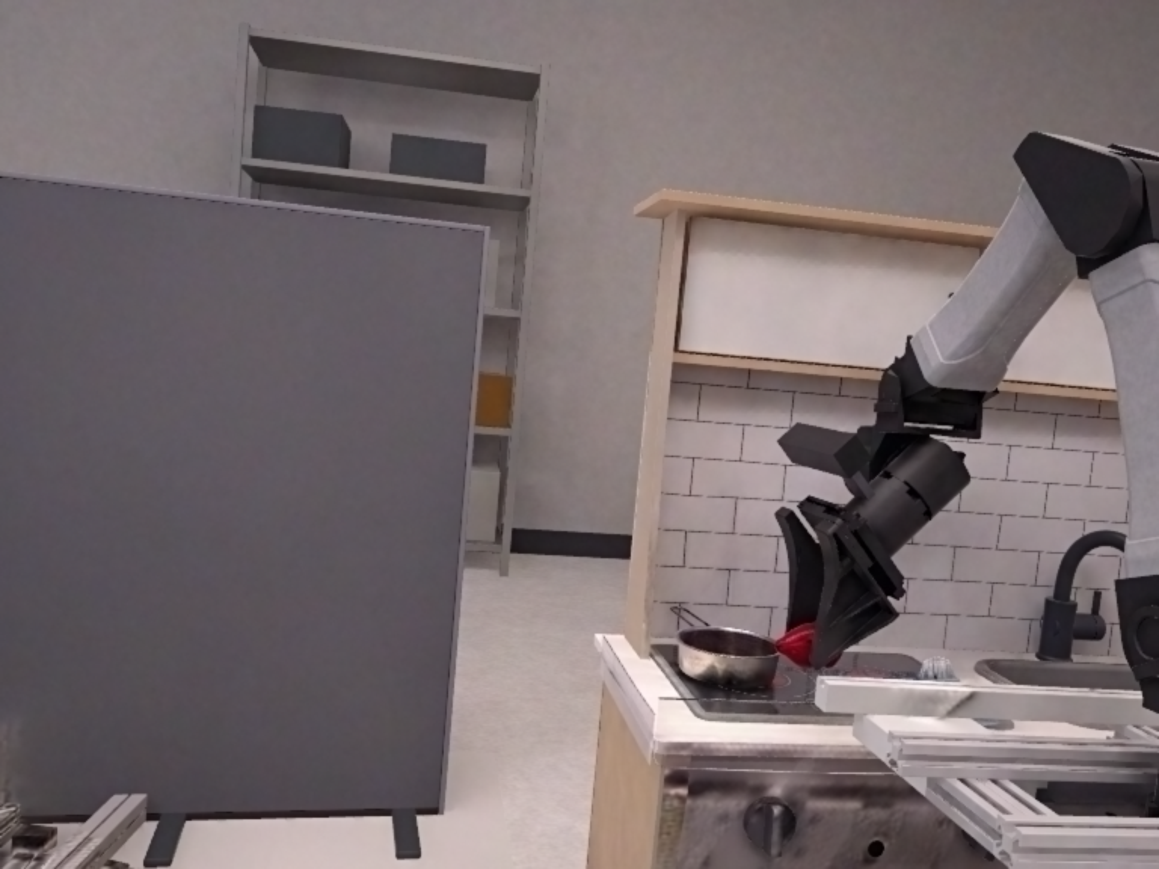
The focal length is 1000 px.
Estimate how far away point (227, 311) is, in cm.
157.3
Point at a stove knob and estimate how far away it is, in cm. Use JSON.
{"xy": [768, 819], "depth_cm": 76.0}
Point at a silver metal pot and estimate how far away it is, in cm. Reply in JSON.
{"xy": [729, 649], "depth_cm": 95.5}
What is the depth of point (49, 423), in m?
1.531
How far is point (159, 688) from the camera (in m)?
1.605
